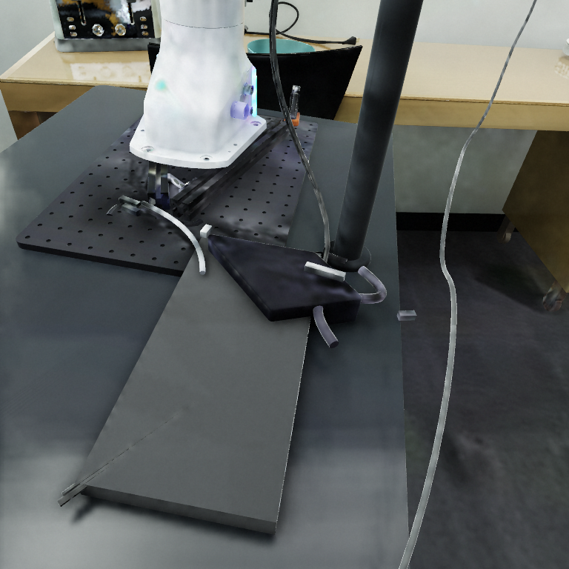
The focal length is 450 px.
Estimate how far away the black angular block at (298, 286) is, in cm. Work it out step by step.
Physical size ~ 13.9 cm
Opposite edges: (231, 275), (361, 298)
Size in pixels = sqrt((361 - 231)**2 + (298 - 275)**2) = 132 px
Distance = focal length * physical size / size in pixels = 450 * 13.9 / 132 = 47.4 cm
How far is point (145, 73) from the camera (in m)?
1.128
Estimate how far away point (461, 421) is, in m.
1.371
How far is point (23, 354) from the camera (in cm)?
41.6
